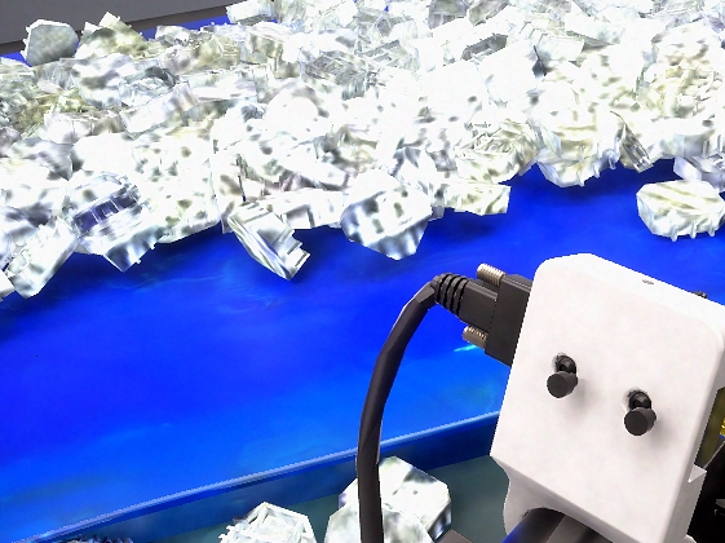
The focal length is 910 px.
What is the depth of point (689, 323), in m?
0.194
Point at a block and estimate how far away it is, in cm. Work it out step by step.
Location: (282, 257)
Opposite edges: (232, 212), (301, 265)
Span in the image = √((301 - 232)² + (265 - 212)²) = 87 px
True span ≈ 5.1 cm
Depth = focal length · true span / span in the image = 910 · 5.1 / 87 = 53.3 cm
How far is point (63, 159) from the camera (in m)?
0.627
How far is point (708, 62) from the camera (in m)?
0.631
